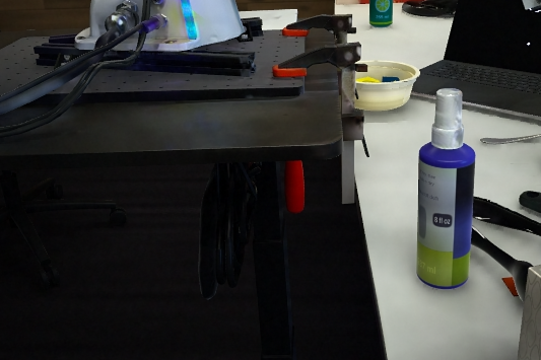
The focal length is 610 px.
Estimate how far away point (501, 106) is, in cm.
102.5
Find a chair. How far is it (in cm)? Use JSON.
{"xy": [11, 210], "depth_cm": 206.9}
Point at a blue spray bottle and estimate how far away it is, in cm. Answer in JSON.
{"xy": [454, 240], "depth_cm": 56.4}
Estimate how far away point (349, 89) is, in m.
0.743
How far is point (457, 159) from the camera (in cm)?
53.8
